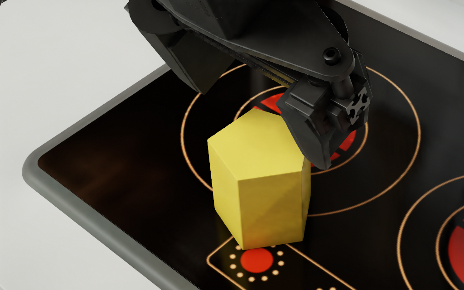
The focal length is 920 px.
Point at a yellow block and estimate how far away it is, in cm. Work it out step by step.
Position in the image: (252, 188)
Opposite edges: (254, 108), (269, 245)
Span in the image = sqrt((269 - 254)**2 + (245 - 108)**2) = 138 px
Actual span ~ 5.5 cm
Depth = focal length * actual span / span in the image = 920 * 5.5 / 138 = 36.7 cm
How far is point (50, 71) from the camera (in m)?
0.463
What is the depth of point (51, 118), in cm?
43.6
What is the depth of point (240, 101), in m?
0.432
